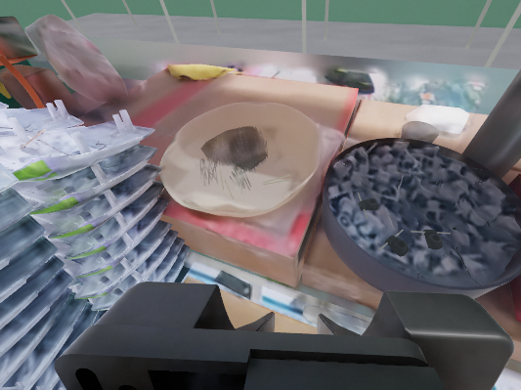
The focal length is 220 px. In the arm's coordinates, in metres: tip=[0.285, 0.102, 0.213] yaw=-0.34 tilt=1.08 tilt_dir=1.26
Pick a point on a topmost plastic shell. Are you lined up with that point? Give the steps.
Topmost plastic shell: pixel (22, 150)
Where the gripper would land if lowered straight down: (299, 343)
Offset right in the picture ≈ -0.228 m
Offset up in the picture ≈ 0.106 m
Picture right, in the arm's axes = (cos(yaw), sin(yaw)) = (cos(-0.34), sin(-0.34)) = (0.943, -0.333)
Picture up, in the arm's axes = (-sin(yaw), cos(yaw)) = (0.333, 0.943)
Move = offset right * picture right + offset up * picture up = -0.228 * (0.943, -0.333) + 0.106 * (0.333, 0.943) = (-0.180, 0.176) m
New position = tip + move = (0.285, 0.102) + (-0.180, 0.176) = (0.105, 0.278) m
Length of the move = sqrt((-0.180)^2 + 0.176^2) = 0.252 m
Lined up (within 0.02 m)? 0.252 >= 0.02, so no
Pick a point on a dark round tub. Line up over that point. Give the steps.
Dark round tub: pixel (343, 243)
Where the gripper would land if lowered straight down: (299, 343)
Offset right in the picture ≈ 0.046 m
Offset up in the picture ≈ 0.080 m
Picture right, in the arm's axes = (cos(yaw), sin(yaw)) = (cos(-0.34), sin(-0.34)) = (0.943, -0.333)
Picture up, in the arm's axes = (-sin(yaw), cos(yaw)) = (0.333, 0.943)
Move = offset right * picture right + offset up * picture up = 0.046 * (0.943, -0.333) + 0.080 * (0.333, 0.943) = (0.070, 0.060) m
New position = tip + move = (0.285, 0.102) + (0.070, 0.060) = (0.355, 0.162) m
Length of the move = sqrt(0.070^2 + 0.060^2) = 0.092 m
Lined up to begin with (within 0.02 m)? 0.092 >= 0.02, so no
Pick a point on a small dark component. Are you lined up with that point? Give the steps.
Small dark component: pixel (400, 244)
Where the gripper would land if lowered straight down: (299, 343)
Offset right in the picture ≈ 0.100 m
Offset up in the picture ≈ 0.076 m
Picture right, in the arm's axes = (cos(yaw), sin(yaw)) = (cos(-0.34), sin(-0.34)) = (0.943, -0.333)
Picture up, in the arm's axes = (-sin(yaw), cos(yaw)) = (0.333, 0.943)
Move = offset right * picture right + offset up * picture up = 0.100 * (0.943, -0.333) + 0.076 * (0.333, 0.943) = (0.120, 0.038) m
New position = tip + move = (0.285, 0.102) + (0.120, 0.038) = (0.405, 0.140) m
Length of the move = sqrt(0.120^2 + 0.038^2) = 0.126 m
Lined up (within 0.02 m)? 0.126 >= 0.02, so no
